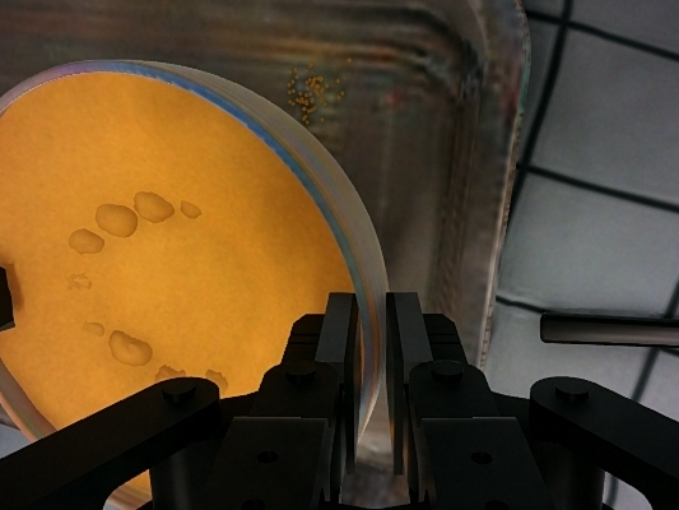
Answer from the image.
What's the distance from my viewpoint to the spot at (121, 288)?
0.190 meters.
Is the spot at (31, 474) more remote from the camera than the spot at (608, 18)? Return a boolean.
False
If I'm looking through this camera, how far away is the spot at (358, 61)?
0.200 meters.
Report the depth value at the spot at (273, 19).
0.206 meters.
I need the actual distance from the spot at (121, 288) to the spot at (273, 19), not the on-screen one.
0.087 meters.
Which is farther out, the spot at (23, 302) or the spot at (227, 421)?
The spot at (23, 302).
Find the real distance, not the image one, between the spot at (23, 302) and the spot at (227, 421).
0.104 meters.
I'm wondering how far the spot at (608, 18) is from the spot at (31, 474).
0.159 meters.
